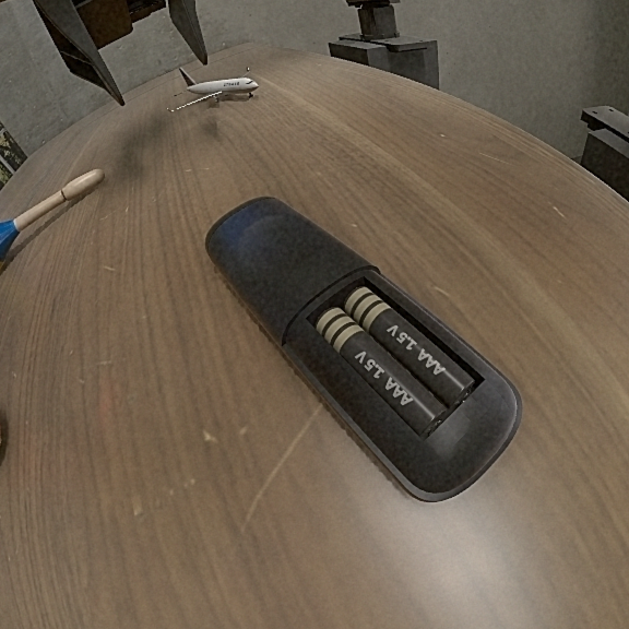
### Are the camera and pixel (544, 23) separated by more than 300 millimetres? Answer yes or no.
Yes.

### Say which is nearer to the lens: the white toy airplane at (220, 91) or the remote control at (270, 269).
The remote control.

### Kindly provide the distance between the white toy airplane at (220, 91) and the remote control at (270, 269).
Approx. 324 millimetres.

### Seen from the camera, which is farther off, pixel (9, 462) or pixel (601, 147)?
Pixel (601, 147).

